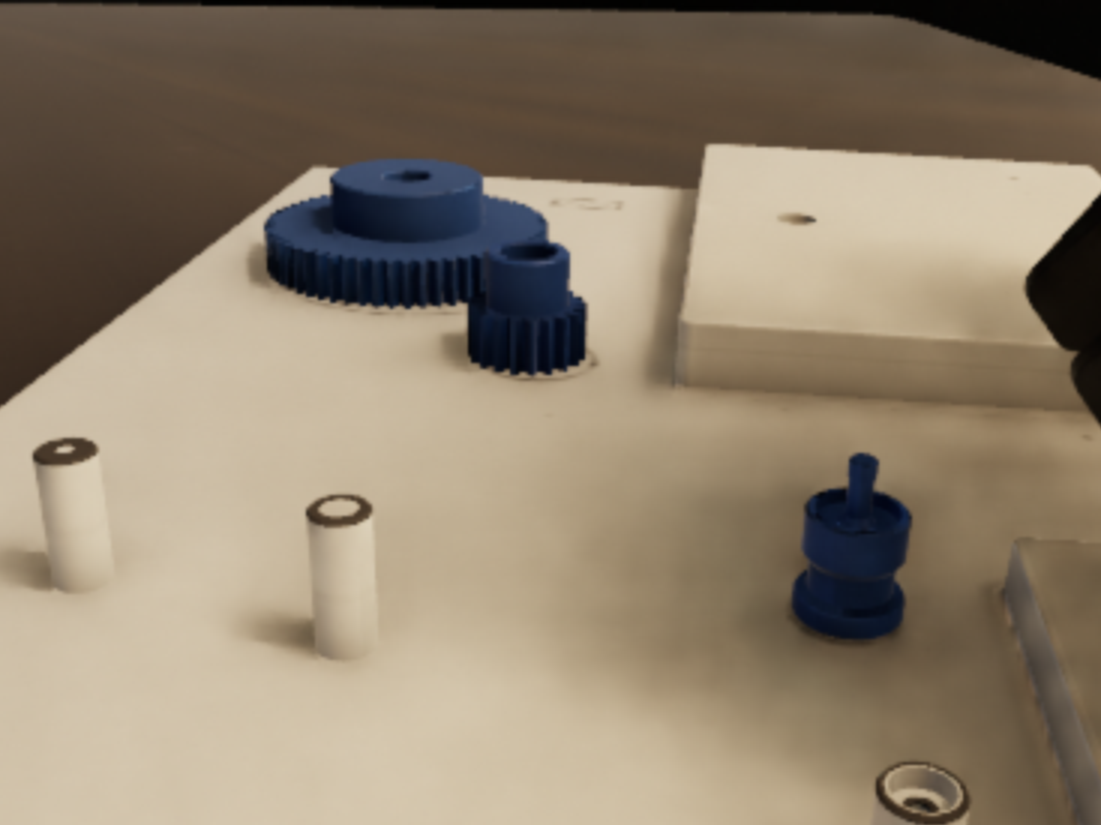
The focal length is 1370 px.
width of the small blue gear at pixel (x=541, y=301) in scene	2.2 cm.
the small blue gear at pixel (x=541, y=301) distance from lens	25.1 cm.
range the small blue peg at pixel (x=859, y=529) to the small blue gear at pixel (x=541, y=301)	9.7 cm.
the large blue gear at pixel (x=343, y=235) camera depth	29.5 cm.
